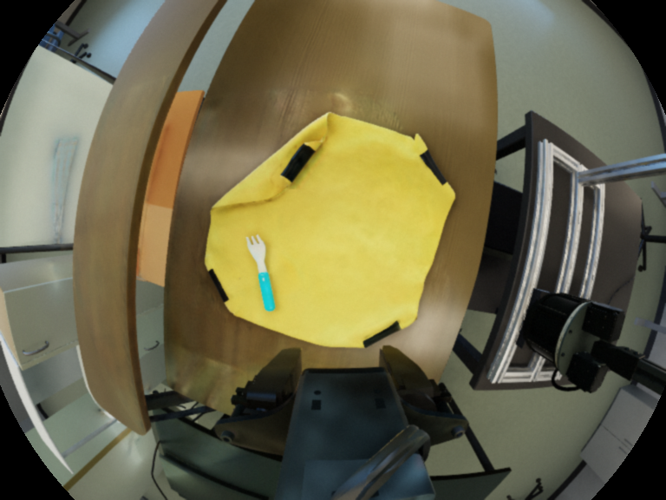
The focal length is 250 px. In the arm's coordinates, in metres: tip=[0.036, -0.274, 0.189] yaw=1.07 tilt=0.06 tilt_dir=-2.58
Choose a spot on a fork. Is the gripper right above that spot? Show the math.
Fork: at (263, 279)
Spot straight below the gripper: (343, 293)
Error right in the image: about -0.099 m
Error up in the image: about 0.018 m
Image right, in the arm's axes = (cos(yaw), sin(yaw)) = (cos(1.07), sin(1.07)) = (0.480, 0.877)
Image up, in the arm's axes = (-sin(yaw), cos(yaw)) = (-0.877, 0.480)
Move = error right * image right + error up * image up = -0.099 * (0.480, 0.877) + 0.018 * (-0.877, 0.480) = (-0.063, -0.078) m
New position = tip + move = (0.036, -0.274) + (-0.063, -0.078) = (-0.027, -0.352) m
Length of the move = sqrt((-0.063)^2 + (-0.078)^2) = 0.100 m
Lined up (within 0.02 m)? 0.100 >= 0.02, so no
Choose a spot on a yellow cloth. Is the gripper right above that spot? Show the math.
Yellow cloth: at (359, 183)
Spot straight below the gripper: (343, 293)
Error right in the image: about 0.020 m
Error up in the image: about 0.134 m
Image right, in the arm's axes = (cos(yaw), sin(yaw)) = (cos(1.07), sin(1.07)) = (0.480, 0.877)
Image up, in the arm's axes = (-sin(yaw), cos(yaw)) = (-0.877, 0.480)
Move = error right * image right + error up * image up = 0.020 * (0.480, 0.877) + 0.134 * (-0.877, 0.480) = (-0.108, 0.082) m
New position = tip + move = (0.036, -0.274) + (-0.108, 0.082) = (-0.072, -0.192) m
Length of the move = sqrt((-0.108)^2 + 0.082^2) = 0.136 m
Lined up (within 0.02 m)? 0.136 >= 0.02, so no
